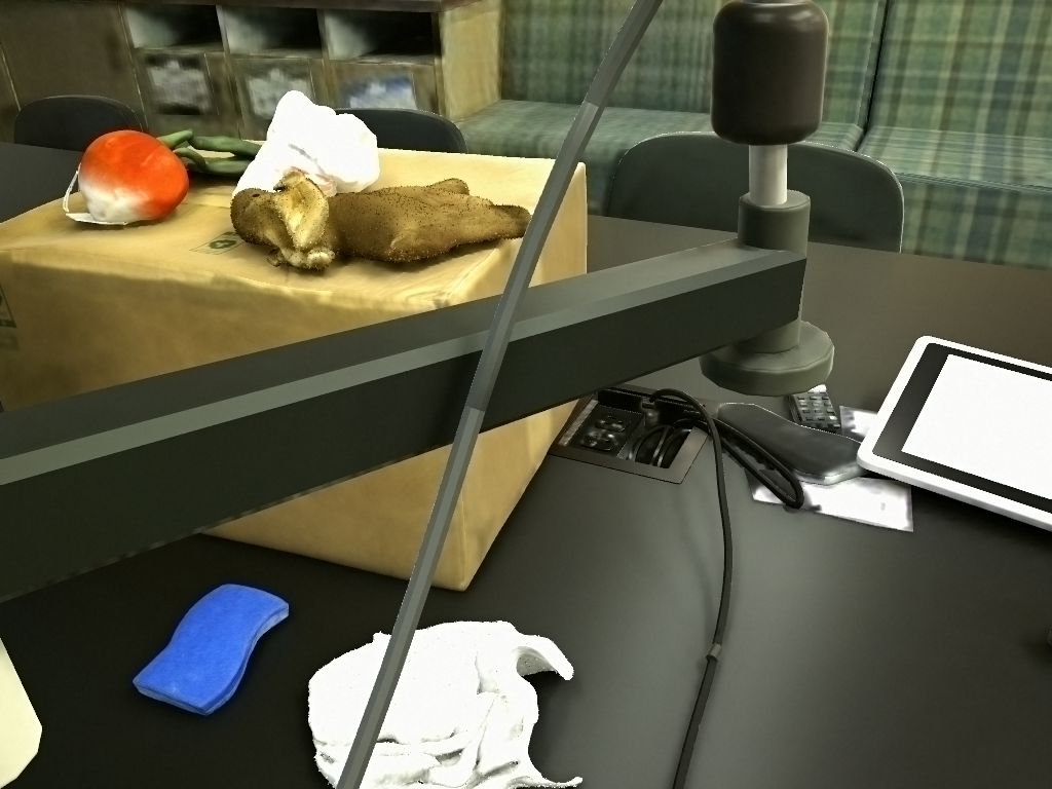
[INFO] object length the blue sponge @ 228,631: 112 mm
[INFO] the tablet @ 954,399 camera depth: 898 mm
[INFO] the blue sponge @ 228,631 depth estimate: 711 mm
